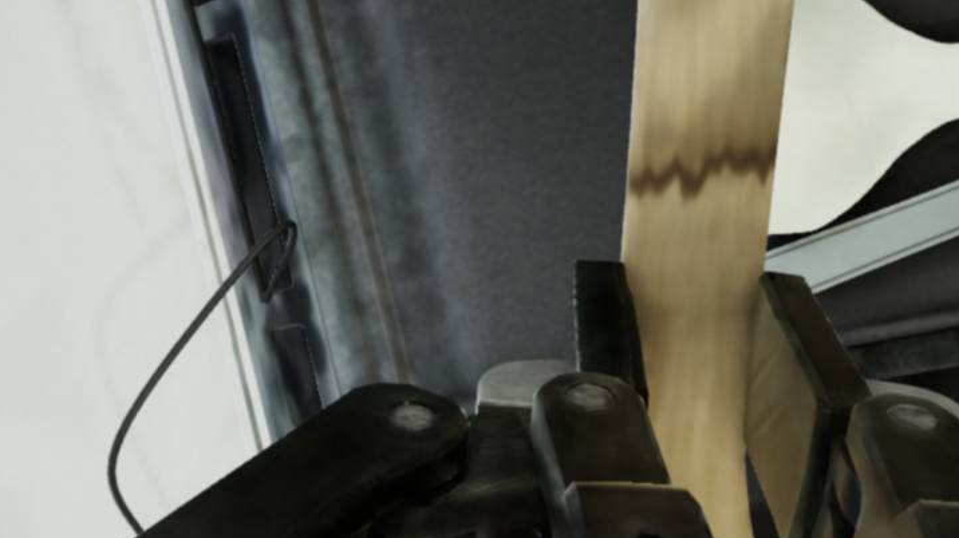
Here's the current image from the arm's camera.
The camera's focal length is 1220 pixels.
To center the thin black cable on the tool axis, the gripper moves 16 centimeters to the left and 15 centimeters down.
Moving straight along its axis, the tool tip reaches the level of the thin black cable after 25 centimeters.
